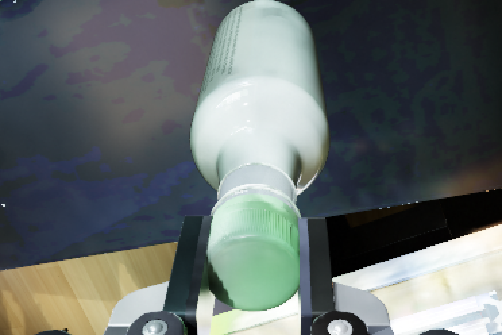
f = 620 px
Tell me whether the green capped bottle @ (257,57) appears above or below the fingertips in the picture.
above
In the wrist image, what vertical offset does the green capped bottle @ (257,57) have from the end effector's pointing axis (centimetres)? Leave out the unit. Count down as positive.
-2.7
